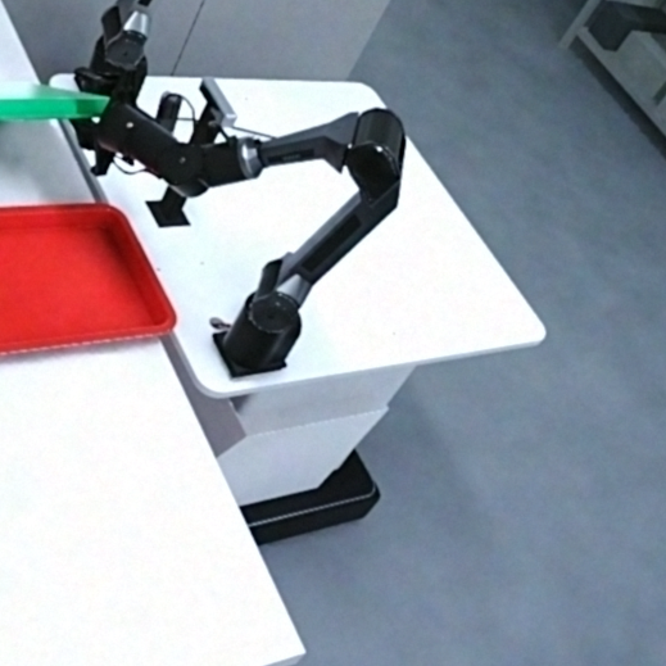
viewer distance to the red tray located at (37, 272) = 5.3 feet
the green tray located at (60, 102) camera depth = 5.1 feet
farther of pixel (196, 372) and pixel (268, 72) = pixel (268, 72)
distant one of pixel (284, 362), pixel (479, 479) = pixel (479, 479)
